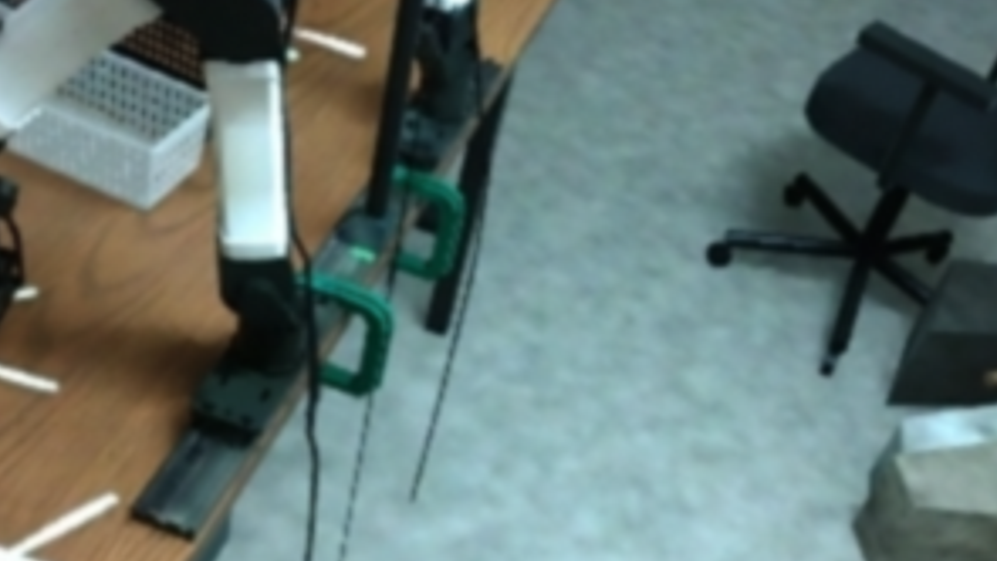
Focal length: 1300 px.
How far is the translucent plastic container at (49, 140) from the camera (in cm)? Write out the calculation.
Physical size ≈ 14.8 cm
Edges: (88, 185), (141, 64)
Size in the image = √((141 - 88)² + (185 - 64)²) = 132 px
Distance = focal length · physical size / size in the image = 1300 · 14.8 / 132 = 145.8 cm
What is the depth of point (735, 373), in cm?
262.7
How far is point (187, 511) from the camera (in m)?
1.116
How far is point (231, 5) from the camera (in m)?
0.930
